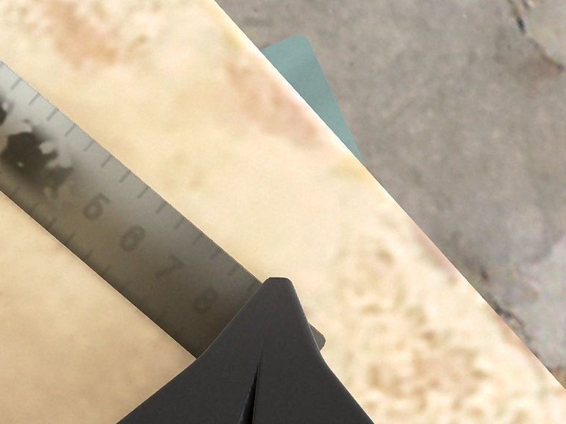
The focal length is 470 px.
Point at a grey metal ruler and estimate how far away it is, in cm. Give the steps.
Position in the image: (78, 206)
Opposite edges: (33, 219), (98, 142)
Size in pixels = √((98 − 33)² + (219 − 142)²) = 101 px
True size ≈ 2.1 cm
Distance from the camera = focal length × true size / size in pixels = 470 × 2.1 / 101 = 9.8 cm
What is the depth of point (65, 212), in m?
0.097
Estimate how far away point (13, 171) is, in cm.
9.7
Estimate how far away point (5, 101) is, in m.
0.098
